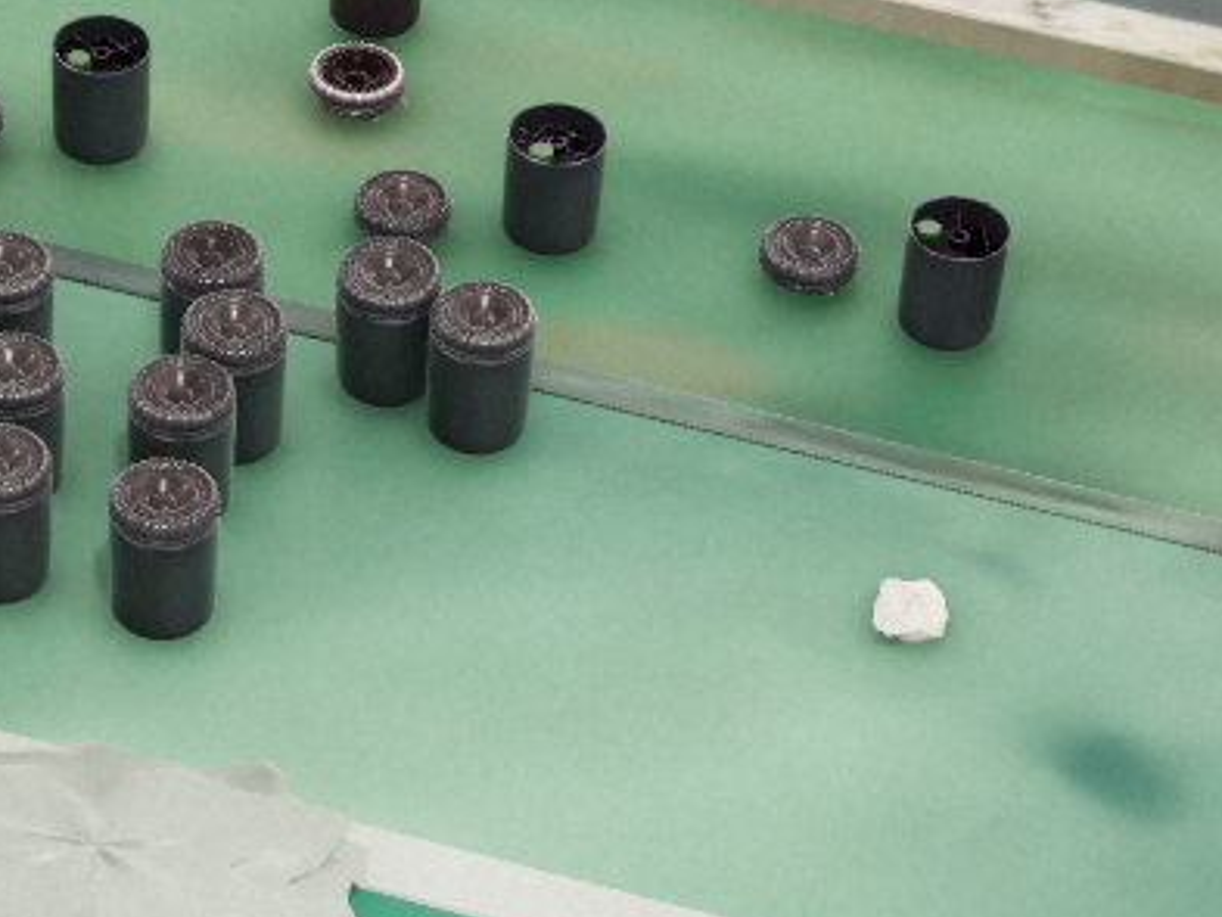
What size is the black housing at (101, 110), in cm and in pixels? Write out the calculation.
True size: about 9.3 cm
Edges: (101, 15), (101, 163)
Size in the image = 163 - 15 = 148 px
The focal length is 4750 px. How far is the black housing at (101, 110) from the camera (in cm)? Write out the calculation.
Distance = focal length * true size / size in the image = 4750 * 9.3 / 148 = 298.5 cm
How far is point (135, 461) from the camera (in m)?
2.69
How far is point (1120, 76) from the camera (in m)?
3.06
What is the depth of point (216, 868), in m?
2.46
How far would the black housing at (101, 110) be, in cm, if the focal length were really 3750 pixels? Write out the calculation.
Distance = focal length * true size / size in the image = 3750 * 9.3 / 148 = 235.6 cm
